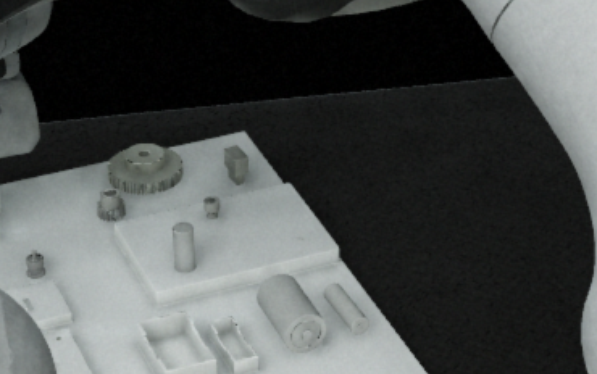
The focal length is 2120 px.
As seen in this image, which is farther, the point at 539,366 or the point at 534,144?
the point at 534,144

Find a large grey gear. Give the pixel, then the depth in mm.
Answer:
(146,166), 1739 mm

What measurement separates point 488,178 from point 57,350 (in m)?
0.42

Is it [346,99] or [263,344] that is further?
[346,99]

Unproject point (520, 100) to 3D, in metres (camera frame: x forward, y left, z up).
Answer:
(1.866, -0.196, 0.076)

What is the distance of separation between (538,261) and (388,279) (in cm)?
12.0

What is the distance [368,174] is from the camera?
5.806ft

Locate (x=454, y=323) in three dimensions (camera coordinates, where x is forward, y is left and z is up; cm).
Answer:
(159.0, -11.7, -10.2)

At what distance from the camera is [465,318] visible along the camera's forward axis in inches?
62.81

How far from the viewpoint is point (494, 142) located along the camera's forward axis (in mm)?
1808

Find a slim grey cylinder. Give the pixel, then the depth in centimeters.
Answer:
[346, 311], 157.1 centimeters

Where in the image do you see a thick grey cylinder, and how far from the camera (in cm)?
[294, 321], 153.2 cm

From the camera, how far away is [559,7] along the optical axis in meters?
1.05

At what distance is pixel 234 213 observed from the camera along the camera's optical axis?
1686 millimetres

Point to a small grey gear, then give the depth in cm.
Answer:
(115, 207), 170.0 cm

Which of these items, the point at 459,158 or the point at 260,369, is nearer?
the point at 260,369

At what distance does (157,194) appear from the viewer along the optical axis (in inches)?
68.38

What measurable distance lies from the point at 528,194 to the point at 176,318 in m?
0.34

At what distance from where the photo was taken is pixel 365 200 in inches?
68.35

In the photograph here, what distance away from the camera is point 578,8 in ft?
3.44

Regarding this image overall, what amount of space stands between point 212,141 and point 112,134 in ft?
0.29

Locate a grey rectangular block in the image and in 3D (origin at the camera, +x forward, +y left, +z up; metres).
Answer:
(236, 162), at (1.731, 0.051, 0.020)

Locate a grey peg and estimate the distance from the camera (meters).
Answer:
(186, 263), 1.613 meters
